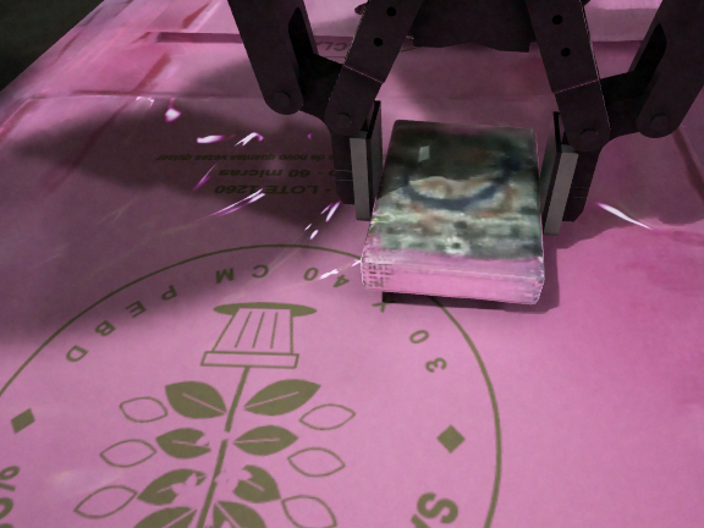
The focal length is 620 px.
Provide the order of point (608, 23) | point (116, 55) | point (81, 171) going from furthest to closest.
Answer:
point (116, 55)
point (608, 23)
point (81, 171)

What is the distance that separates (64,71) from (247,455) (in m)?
0.284

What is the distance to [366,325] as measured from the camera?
0.660ft

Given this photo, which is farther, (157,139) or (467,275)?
(157,139)

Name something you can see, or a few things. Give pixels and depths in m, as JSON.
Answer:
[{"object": "patterned block", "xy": [476, 229], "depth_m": 0.195}]

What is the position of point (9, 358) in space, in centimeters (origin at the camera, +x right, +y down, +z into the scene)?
(-11.1, 3.1, 21.0)

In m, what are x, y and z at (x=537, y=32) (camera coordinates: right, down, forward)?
(0.046, -0.058, 0.151)

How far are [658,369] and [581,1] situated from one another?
104 millimetres

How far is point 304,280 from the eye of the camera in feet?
0.719

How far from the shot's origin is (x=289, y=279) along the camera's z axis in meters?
0.221

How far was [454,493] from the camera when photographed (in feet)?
0.518

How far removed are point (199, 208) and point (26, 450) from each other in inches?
4.30

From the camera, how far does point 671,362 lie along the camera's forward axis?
17.6cm

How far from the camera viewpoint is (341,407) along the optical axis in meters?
0.181

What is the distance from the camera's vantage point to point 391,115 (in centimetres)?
29.3

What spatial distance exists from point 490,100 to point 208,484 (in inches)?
8.44

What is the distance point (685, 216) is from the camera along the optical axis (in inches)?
8.63

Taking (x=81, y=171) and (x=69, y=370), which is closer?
(x=69, y=370)
